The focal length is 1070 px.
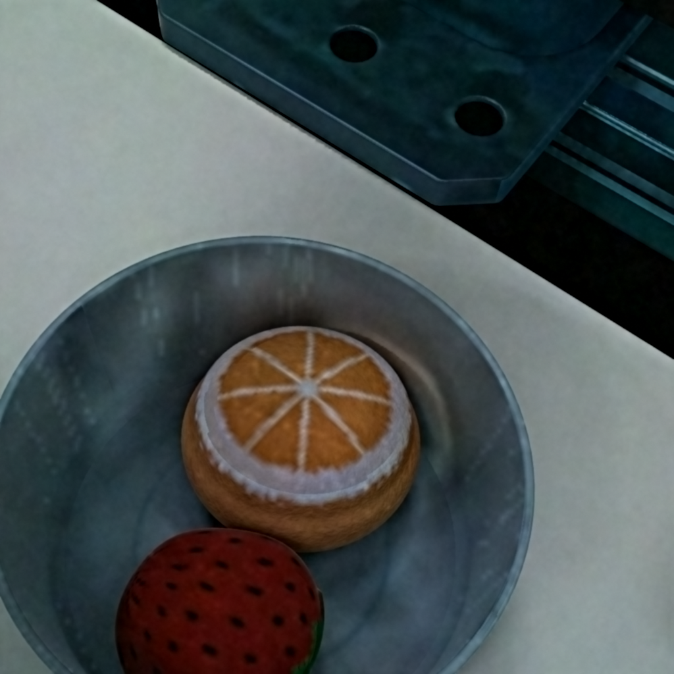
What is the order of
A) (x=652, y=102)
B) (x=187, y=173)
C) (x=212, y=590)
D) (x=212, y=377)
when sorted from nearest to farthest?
(x=212, y=590) → (x=212, y=377) → (x=187, y=173) → (x=652, y=102)

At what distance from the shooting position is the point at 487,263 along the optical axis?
0.32 meters

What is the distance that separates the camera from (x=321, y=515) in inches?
9.32

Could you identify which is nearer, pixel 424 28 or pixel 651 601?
pixel 651 601

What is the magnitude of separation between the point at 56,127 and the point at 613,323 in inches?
7.03

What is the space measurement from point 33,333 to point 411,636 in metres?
0.13

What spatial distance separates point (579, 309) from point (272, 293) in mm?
98

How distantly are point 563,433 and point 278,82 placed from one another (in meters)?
0.14

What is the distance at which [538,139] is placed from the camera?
0.33m

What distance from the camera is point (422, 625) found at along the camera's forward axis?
0.844 feet

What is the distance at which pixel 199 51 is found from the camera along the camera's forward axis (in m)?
0.34

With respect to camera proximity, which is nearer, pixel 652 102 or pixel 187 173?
pixel 187 173

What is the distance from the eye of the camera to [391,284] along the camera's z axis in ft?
0.81

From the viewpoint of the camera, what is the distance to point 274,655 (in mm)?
217

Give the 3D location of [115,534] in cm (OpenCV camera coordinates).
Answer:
(-5.5, 4.9, 26.5)

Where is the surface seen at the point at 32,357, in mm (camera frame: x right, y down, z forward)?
(-65, 4, 229)

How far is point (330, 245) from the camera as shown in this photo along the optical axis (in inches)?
9.74
